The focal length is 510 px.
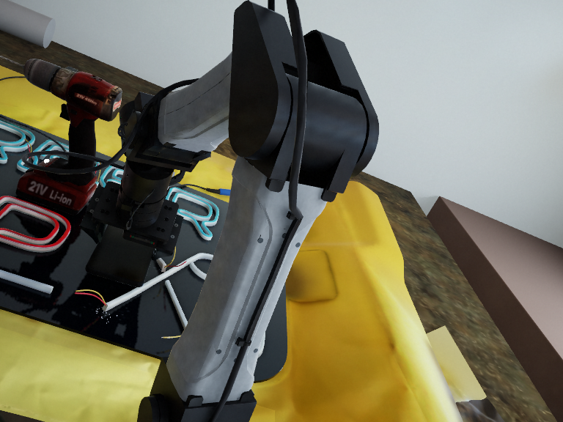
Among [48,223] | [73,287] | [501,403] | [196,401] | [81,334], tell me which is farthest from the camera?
[501,403]

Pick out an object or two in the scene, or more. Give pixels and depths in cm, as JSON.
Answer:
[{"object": "red black cordless drill", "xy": [100, 94], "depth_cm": 74.7}]

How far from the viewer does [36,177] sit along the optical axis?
2.613 feet

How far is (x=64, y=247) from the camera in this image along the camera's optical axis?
0.75 metres

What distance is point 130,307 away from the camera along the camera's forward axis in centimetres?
70.0

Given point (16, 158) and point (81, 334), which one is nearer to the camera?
point (81, 334)

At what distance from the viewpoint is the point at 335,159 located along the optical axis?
0.36 meters

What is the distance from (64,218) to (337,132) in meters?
0.59

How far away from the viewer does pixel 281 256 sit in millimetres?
367

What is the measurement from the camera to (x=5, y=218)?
74.9cm

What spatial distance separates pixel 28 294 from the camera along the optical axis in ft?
2.10

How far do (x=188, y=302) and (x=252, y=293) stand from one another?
0.41 metres

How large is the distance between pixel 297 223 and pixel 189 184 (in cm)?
78.2

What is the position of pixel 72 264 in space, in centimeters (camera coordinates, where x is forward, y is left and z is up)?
(72.6, 29.9, -7.6)

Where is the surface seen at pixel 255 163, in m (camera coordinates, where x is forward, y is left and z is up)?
(0.352, 0.018, 0.033)

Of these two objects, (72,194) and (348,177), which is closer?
(348,177)

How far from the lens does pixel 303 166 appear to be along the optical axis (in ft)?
1.18

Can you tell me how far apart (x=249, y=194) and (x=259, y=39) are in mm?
106
